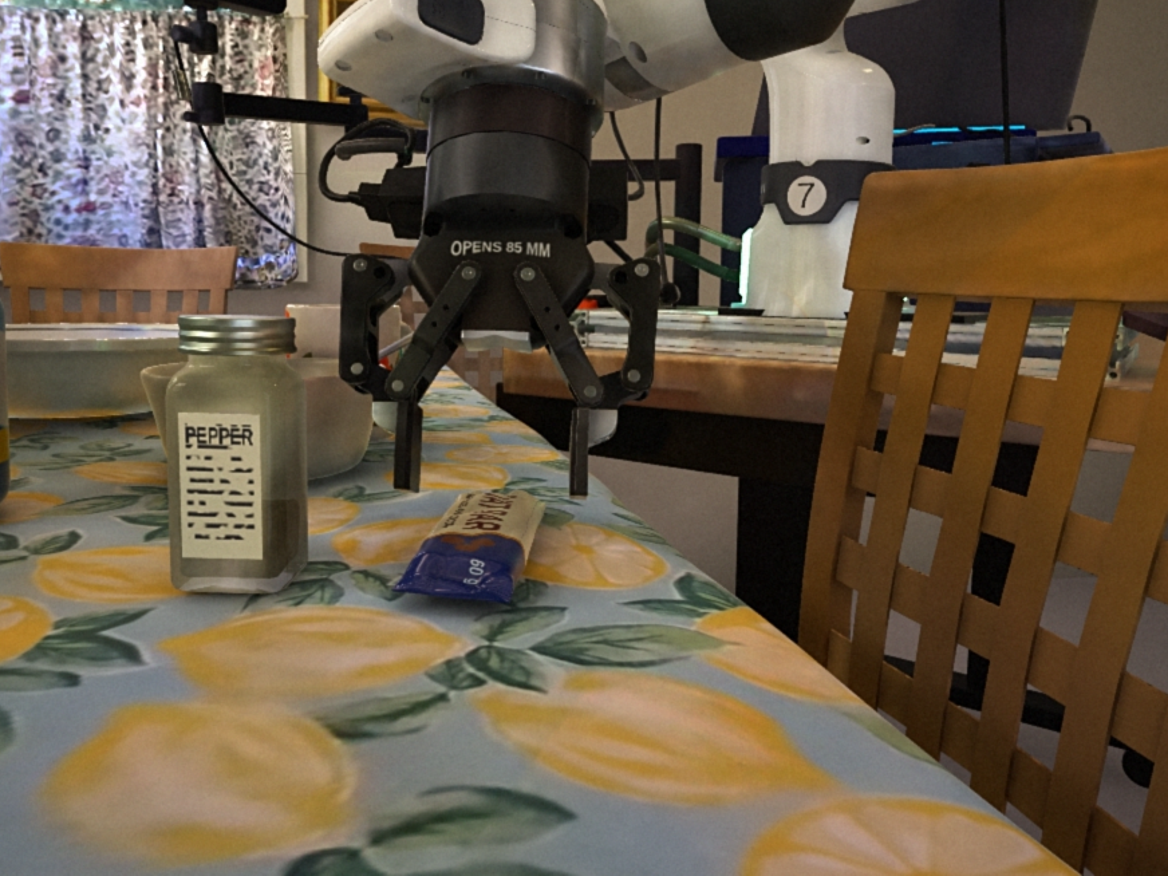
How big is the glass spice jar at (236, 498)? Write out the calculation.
Physical size: about 8.6 cm
Edges: (235, 356), (238, 593)
Size in the image = sqrt((238 - 235)^2 + (593 - 356)^2) = 237 px
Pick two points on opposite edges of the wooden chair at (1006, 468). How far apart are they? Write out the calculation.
Physical size: about 37.0 cm
Edges: (1006, 165), (1006, 805)
Size in the image = 805 - 165 = 640 px
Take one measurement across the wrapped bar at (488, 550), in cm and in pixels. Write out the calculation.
Physical size: about 4.1 cm
Edges: (431, 531), (526, 564)
Size in the image = sqrt((526 - 431)^2 + (564 - 531)^2) = 101 px
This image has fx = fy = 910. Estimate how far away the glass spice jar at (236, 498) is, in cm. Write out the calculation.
Depth = focal length * physical size / size in the image = 910 * 8.6 / 237 = 33.0 cm
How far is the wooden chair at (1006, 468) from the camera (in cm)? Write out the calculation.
Depth = focal length * physical size / size in the image = 910 * 37.0 / 640 = 52.6 cm
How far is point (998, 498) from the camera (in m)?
0.520
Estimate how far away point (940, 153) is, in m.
0.976
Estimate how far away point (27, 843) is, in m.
0.187
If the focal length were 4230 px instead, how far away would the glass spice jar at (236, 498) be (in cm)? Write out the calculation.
Depth = focal length * physical size / size in the image = 4230 * 8.6 / 237 = 153.5 cm
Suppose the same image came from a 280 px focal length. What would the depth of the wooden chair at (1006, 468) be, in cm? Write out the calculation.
Depth = focal length * physical size / size in the image = 280 * 37.0 / 640 = 16.2 cm
